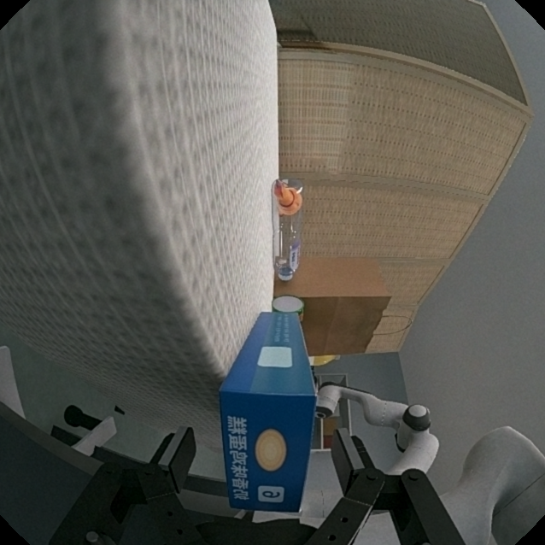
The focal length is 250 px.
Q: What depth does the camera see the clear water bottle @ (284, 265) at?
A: That's 514 mm.
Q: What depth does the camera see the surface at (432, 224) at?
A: That's 997 mm.
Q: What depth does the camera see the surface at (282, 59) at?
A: That's 524 mm.
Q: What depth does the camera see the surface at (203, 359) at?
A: That's 96 mm.
